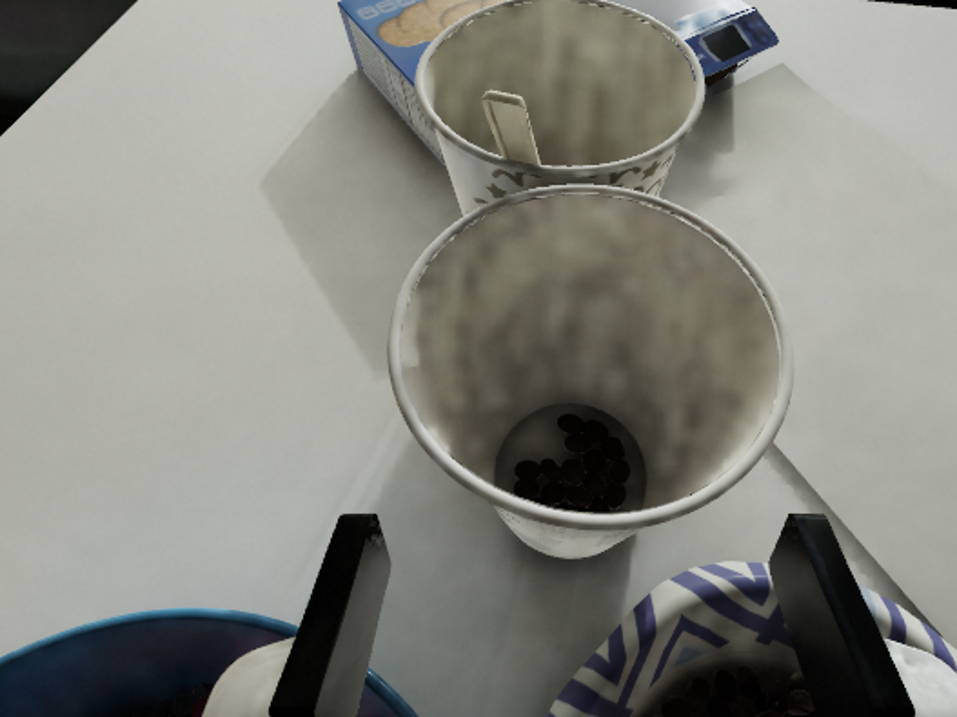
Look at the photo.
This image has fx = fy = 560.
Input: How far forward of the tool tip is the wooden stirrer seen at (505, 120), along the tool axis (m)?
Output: Roughly 0.048 metres.
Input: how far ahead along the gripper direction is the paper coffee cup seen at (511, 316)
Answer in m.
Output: Roughly 0.061 metres.
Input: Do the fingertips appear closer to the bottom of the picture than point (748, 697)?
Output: No.
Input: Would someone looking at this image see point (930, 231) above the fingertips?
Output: Yes.
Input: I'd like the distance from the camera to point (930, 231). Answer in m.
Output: Roughly 0.290 metres.
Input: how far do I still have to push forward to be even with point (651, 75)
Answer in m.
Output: Roughly 0.130 metres.
